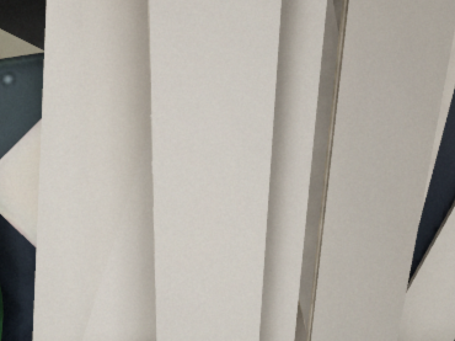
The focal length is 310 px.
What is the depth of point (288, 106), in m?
0.080
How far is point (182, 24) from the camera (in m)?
0.064
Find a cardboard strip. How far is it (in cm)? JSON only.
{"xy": [379, 192], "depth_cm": 8.6}
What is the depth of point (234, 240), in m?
0.075
